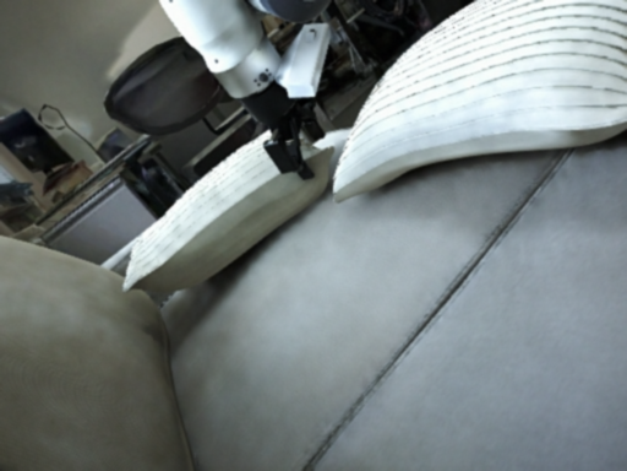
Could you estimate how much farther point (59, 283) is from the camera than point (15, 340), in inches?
About 11.7 inches.
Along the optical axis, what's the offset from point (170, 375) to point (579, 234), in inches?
About -14.0 inches.
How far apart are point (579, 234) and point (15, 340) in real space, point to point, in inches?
About 19.9 inches.
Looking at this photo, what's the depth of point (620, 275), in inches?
About 12.2 inches.
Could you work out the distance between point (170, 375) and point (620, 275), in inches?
About 23.4 inches.
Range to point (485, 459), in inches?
About 11.4 inches.
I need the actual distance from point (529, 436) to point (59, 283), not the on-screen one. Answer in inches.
About 28.3 inches.
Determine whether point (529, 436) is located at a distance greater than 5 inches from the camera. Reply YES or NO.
YES.
